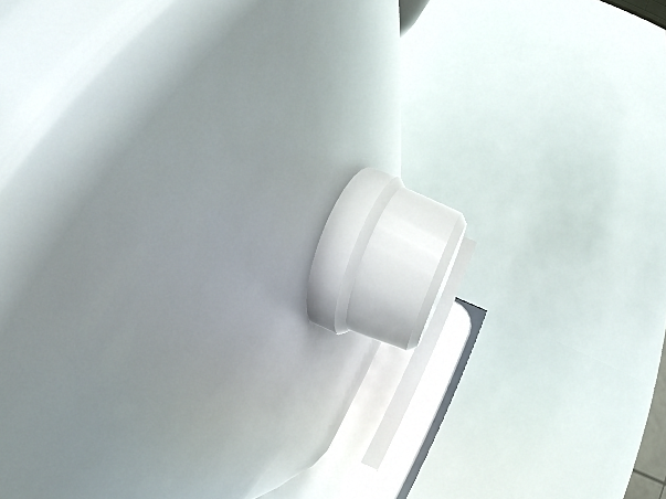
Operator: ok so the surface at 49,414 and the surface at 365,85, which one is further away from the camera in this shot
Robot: the surface at 365,85
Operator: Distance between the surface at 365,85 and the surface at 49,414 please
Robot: about 0.079 metres
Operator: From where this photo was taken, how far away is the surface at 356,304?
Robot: about 0.097 metres
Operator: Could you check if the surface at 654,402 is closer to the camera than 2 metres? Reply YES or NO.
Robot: YES
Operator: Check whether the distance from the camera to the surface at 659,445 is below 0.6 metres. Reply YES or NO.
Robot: NO
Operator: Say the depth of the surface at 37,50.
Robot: about 0.033 metres
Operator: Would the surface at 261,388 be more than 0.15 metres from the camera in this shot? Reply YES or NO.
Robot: NO
